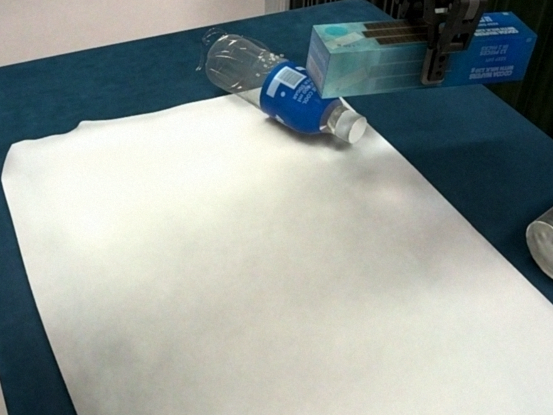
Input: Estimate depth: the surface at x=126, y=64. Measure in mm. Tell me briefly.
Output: Roughly 899 mm.
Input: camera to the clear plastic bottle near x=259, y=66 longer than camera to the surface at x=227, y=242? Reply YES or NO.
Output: YES
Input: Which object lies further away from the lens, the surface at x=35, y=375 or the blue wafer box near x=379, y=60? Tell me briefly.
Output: The blue wafer box near x=379, y=60, I'd say.
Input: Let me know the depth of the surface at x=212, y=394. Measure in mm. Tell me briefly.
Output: Around 536 mm.
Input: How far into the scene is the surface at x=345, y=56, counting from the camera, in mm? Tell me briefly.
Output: Approximately 645 mm.
